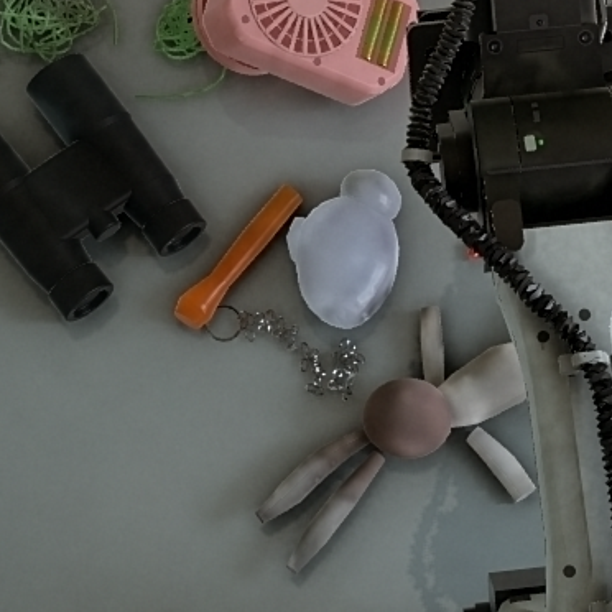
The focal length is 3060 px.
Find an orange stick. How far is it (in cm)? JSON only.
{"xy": [186, 310], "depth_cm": 164.5}
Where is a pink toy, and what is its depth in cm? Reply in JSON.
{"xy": [295, 4], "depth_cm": 165.5}
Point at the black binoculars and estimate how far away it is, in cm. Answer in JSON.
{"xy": [20, 203], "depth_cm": 164.6}
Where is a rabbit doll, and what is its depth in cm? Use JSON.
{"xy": [420, 417], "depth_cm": 160.9}
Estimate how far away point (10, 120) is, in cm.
170.2
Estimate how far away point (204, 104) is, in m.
1.709
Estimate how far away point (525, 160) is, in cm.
122.1
